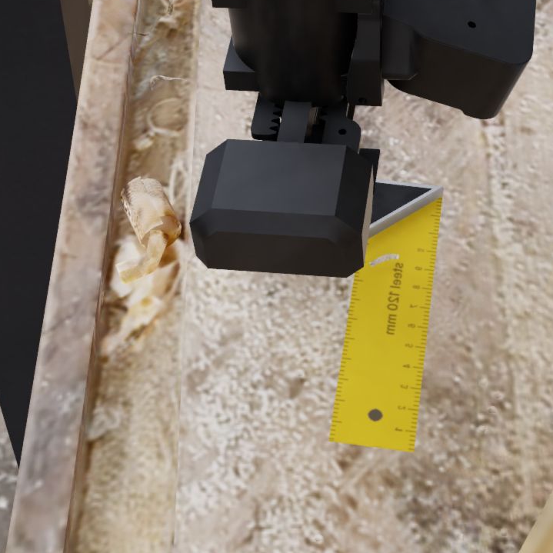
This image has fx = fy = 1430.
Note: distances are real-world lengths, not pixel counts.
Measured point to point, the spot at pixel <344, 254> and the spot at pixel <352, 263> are 8 mm apart.
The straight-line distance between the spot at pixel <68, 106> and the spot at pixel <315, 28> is 737 mm.
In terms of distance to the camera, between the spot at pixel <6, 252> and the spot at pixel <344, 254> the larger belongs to the spot at pixel <6, 252>.
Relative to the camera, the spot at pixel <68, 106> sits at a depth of 1217 mm.
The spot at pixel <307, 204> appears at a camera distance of 497 mm.
